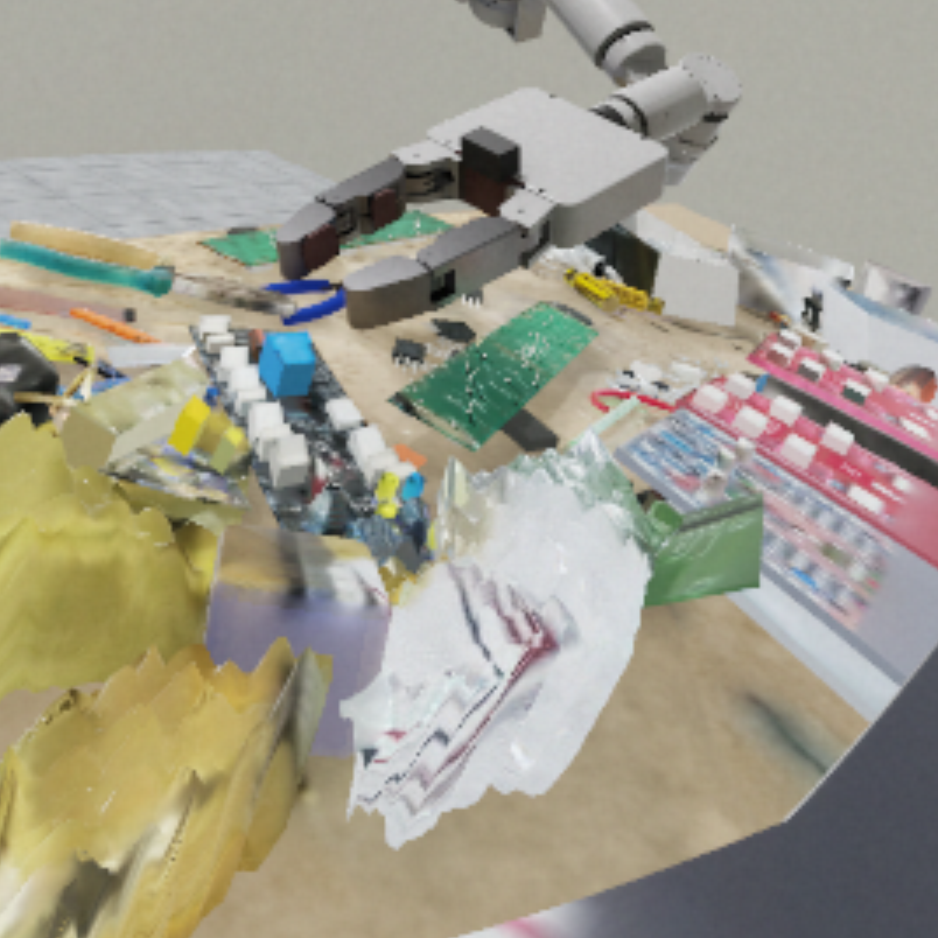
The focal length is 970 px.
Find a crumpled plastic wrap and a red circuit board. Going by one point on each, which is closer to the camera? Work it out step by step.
Crumpled plastic wrap: at (463, 701), depth ≈ 24.4 cm
Red circuit board: at (904, 523), depth ≈ 51.4 cm
Compare the depths: 24.4 < 51.4
Answer: crumpled plastic wrap
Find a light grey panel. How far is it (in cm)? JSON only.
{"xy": [796, 628], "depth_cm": 39.7}
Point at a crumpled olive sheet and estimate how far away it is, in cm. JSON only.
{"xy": [225, 750], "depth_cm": 20.3}
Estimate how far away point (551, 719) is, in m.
0.29
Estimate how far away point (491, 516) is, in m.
0.35
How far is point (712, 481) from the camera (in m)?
0.47
